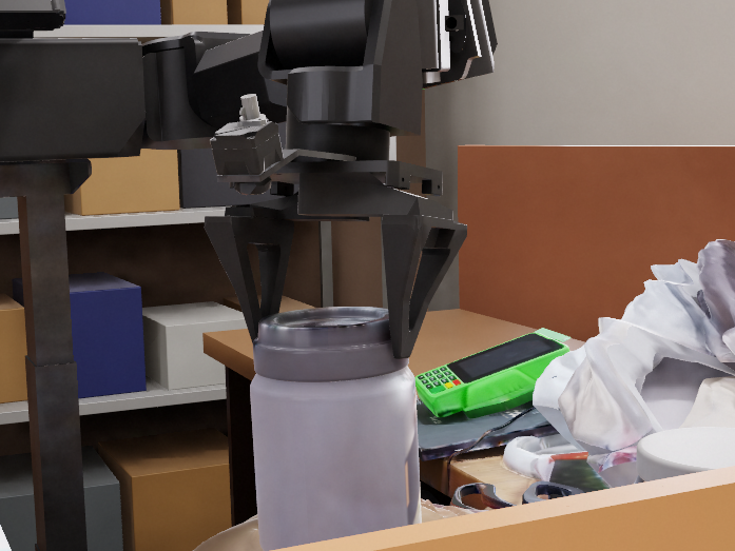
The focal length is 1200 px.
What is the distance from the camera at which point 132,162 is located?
8.361ft

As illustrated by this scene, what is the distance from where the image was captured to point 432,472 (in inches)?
49.14

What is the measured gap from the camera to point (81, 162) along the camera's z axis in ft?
3.959

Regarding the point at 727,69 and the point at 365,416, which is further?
the point at 727,69

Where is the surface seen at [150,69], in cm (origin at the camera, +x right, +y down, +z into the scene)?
(-21.8, -20.8, 119.7)

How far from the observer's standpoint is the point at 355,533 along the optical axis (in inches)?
24.52

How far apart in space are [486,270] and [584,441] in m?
1.132

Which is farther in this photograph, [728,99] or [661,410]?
[728,99]

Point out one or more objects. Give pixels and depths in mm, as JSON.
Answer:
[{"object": "green card machine", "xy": [510, 387], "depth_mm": 1293}]

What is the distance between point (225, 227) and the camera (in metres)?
0.650

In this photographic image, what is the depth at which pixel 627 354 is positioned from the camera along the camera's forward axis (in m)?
1.011

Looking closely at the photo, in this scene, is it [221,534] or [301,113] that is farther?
[221,534]

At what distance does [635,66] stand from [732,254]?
141.0 centimetres

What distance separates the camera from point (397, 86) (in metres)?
0.634

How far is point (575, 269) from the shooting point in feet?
6.161

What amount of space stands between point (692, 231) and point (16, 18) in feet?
3.113

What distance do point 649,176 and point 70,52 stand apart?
0.880 metres

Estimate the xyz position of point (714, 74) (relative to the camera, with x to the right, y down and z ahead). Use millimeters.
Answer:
(617, -359, 2185)
